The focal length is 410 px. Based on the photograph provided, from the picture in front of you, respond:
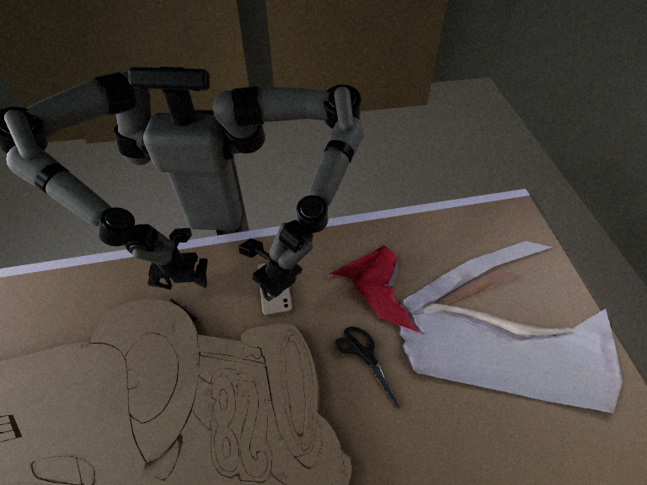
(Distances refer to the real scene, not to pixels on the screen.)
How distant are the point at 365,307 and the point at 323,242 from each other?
0.244 meters

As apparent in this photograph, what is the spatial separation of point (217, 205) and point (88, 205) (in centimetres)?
44.6

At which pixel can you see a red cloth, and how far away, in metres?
(367, 269), 1.139 metres

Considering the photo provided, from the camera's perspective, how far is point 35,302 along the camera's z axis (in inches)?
43.00

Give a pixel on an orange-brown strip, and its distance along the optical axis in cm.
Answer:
[504, 277], 116.0 cm

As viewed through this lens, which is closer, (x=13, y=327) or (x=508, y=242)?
(x=13, y=327)

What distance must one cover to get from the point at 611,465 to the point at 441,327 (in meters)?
0.449

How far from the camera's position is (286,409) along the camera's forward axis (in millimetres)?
913

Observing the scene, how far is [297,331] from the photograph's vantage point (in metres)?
1.025

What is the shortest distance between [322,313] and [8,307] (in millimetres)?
836

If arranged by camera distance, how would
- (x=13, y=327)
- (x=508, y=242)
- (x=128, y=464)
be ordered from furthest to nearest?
1. (x=508, y=242)
2. (x=13, y=327)
3. (x=128, y=464)

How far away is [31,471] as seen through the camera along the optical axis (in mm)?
833

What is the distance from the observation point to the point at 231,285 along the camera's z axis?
1134 mm

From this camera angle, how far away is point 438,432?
91.6cm

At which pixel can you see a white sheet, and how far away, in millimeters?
(590, 349), 1032 millimeters

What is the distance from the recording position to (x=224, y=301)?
3.618 feet

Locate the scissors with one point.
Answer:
(375,365)

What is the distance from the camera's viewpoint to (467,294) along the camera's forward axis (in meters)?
1.126

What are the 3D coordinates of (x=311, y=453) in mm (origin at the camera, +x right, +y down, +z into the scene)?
(-26, 447, 861)

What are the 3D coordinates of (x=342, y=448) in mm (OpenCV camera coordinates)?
(41, 442, 874)
